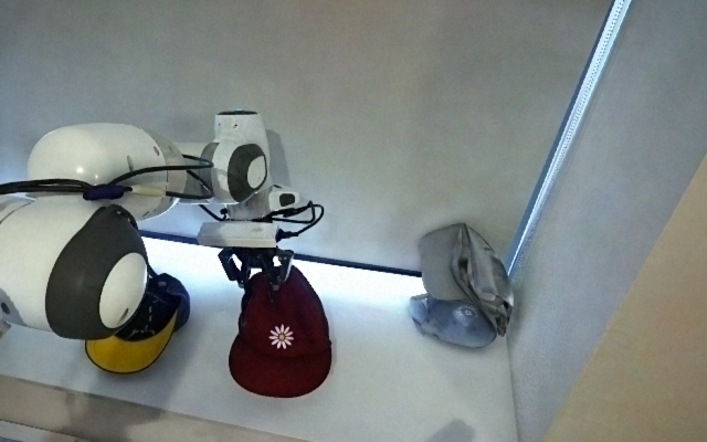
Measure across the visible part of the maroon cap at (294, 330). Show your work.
Actual size ~ 17.6 cm
Opposite edges: (238, 330), (328, 330)
Size in the image = 328 - 238 = 90 px
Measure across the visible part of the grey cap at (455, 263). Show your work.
Actual size ~ 23.5 cm
Opposite edges: (419, 242), (513, 297)
Size in the image = sqrt((513 - 419)**2 + (297 - 242)**2) = 109 px
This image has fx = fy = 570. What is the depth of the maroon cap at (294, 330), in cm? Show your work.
Depth = focal length * actual size / size in the image = 570 * 17.6 / 90 = 111.5 cm
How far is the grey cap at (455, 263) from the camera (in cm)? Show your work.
Depth = focal length * actual size / size in the image = 570 * 23.5 / 109 = 122.9 cm
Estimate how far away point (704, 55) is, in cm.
67.3
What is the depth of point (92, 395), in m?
1.028
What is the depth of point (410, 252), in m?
1.320
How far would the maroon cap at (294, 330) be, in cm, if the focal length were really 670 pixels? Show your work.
Depth = focal length * actual size / size in the image = 670 * 17.6 / 90 = 131.0 cm
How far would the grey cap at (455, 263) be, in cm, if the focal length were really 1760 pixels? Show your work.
Depth = focal length * actual size / size in the image = 1760 * 23.5 / 109 = 379.4 cm
